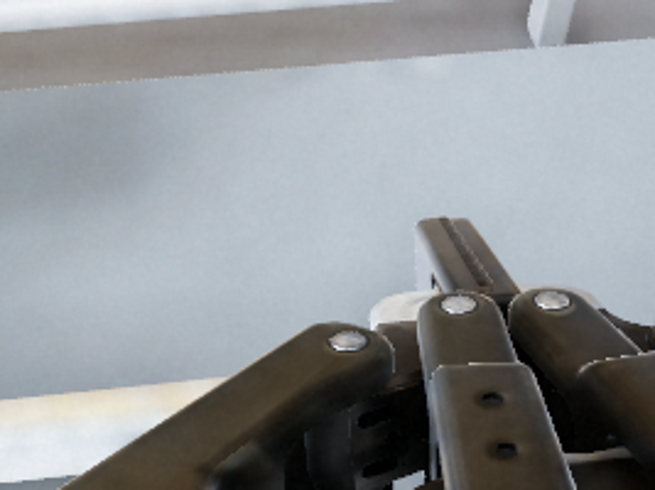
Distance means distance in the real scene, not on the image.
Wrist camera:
I want to know how far the spot at column 158, row 405 is from the spot at column 214, row 243. No need to be exact.
Answer:
7 cm
Estimate how far from the lens the spot at column 158, row 405 is. No need to be exact.
Answer:
16 cm
Does the spot at column 354, row 403 appear deeper in the image than the spot at column 197, row 47? Return a boolean.
Answer:
false
